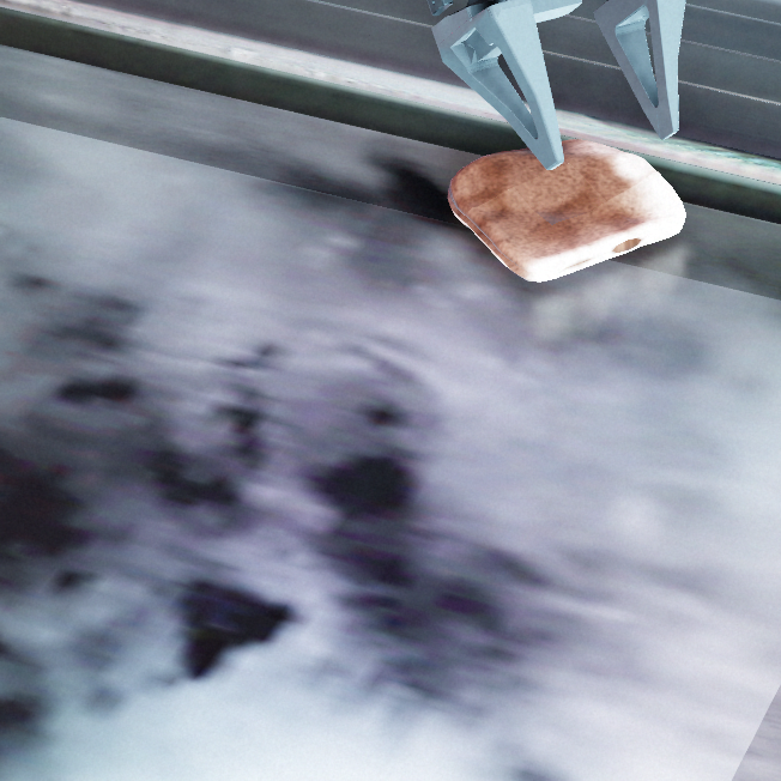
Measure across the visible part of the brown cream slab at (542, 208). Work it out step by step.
Physical size ≈ 8.9 cm
Edges: (475, 233), (653, 168)
Size in pixels = sqrt((653 - 475)^2 + (233 - 168)^2) = 189 px
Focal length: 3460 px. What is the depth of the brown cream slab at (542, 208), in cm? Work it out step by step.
Depth = focal length * physical size / size in pixels = 3460 * 8.9 / 189 = 162.9 cm
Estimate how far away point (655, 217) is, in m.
1.58
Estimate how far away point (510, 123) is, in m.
1.59
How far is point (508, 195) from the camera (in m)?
1.59
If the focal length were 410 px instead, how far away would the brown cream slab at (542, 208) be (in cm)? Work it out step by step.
Depth = focal length * physical size / size in pixels = 410 * 8.9 / 189 = 19.3 cm
